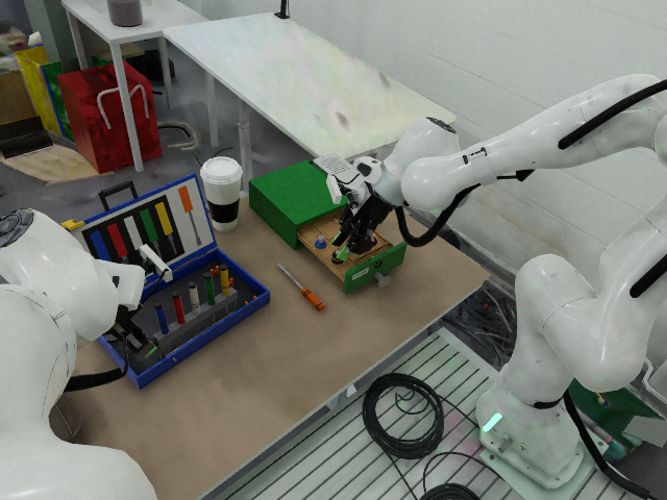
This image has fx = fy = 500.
- What's the distance to the big screwdriver @ (318, 305) from the camera position in cm? Just the number.
= 107.2
- Is the spot at pixel (558, 276) or is the white coffee cup @ (218, 203) the farther one from the camera?
= white coffee cup @ (218, 203)
- Find the depth of the spot at pixel (14, 335). In cm, please. Just the number.
= 29.5
- Depth reading at the spot at pixel (384, 5) in cm? Just the number.
= 244.3
- What's the range from the camera to the spot at pixel (301, 495) in cm? Just the number.
= 93.1
- Estimate how far from the lens the spot at pixel (276, 102) is. In cm, please. Just the number.
= 176.4
- Please verify whether the lens is less than 340 cm from the spot at pixel (567, 93). Answer yes or no.
= yes
- If I'm looking through this camera, how far away is the spot at pixel (20, 248) in cm? Just the number.
= 56.4
